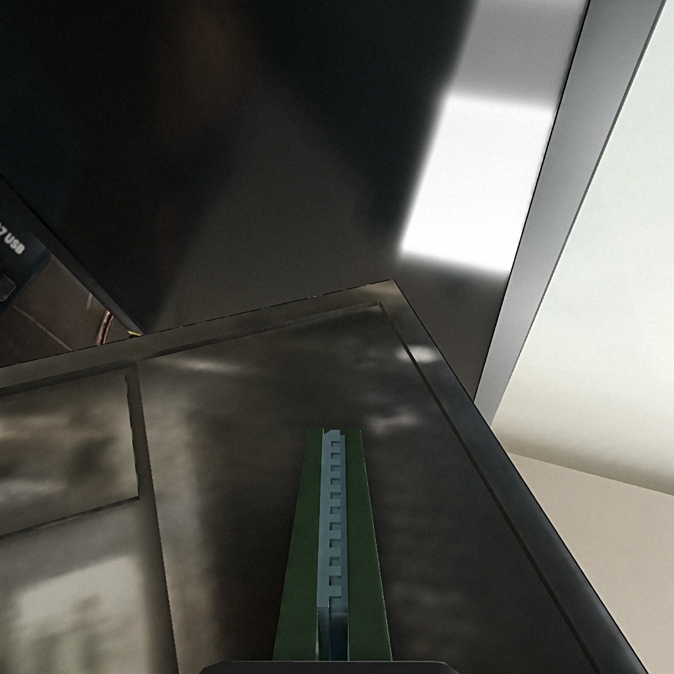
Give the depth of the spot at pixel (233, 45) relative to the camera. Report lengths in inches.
7.3 inches
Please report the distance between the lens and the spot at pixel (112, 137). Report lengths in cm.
25.2 centimeters
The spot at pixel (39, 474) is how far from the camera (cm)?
15.3 centimeters
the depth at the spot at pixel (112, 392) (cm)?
17.3 centimeters
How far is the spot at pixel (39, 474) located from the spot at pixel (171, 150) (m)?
0.149 meters
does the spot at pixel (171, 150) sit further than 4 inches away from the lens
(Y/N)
Y
